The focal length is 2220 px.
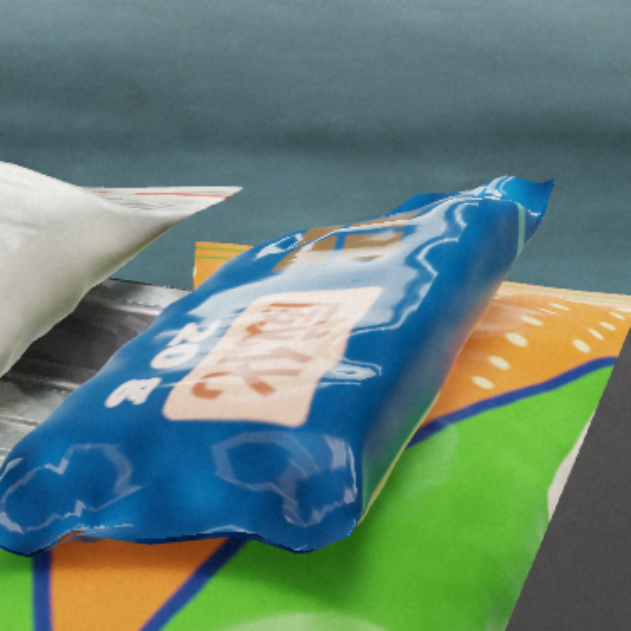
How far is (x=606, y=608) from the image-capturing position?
142mm

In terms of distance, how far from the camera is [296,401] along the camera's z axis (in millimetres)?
302

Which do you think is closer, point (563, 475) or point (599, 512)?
point (599, 512)

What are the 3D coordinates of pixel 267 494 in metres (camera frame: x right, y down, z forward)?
(-0.006, 0.024, 0.296)

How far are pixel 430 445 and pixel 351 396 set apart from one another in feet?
0.100

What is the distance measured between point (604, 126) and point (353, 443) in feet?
1.114

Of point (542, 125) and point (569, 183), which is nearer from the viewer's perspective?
point (569, 183)

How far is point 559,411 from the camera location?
0.357m

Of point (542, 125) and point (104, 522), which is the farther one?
point (542, 125)

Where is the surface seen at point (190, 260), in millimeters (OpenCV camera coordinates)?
(-29, -13, 514)

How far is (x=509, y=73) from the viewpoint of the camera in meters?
0.665

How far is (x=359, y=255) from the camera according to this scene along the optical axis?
13.75 inches

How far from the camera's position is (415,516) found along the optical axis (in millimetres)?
310

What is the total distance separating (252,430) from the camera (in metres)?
0.301

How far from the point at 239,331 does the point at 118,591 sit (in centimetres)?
5.1

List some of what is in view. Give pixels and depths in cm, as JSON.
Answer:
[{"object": "blue snack pack", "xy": [170, 448], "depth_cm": 30.4}]

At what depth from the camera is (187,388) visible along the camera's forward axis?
0.313 meters

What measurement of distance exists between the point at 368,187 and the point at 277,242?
0.199 m
